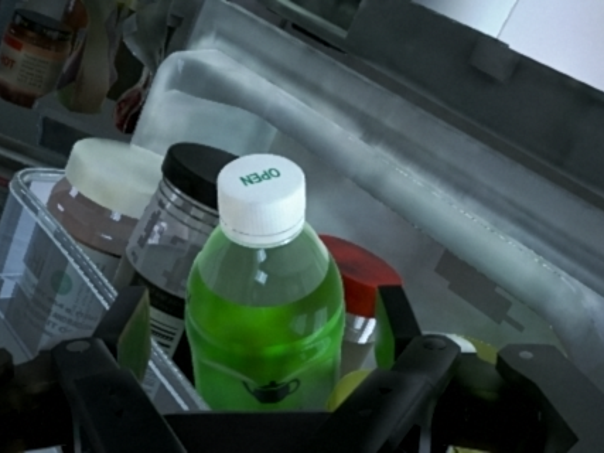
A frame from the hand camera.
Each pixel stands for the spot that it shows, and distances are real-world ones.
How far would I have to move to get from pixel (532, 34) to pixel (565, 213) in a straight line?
About 78 cm
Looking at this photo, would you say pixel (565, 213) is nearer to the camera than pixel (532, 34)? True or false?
True
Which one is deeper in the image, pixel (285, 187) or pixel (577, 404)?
Pixel (285, 187)
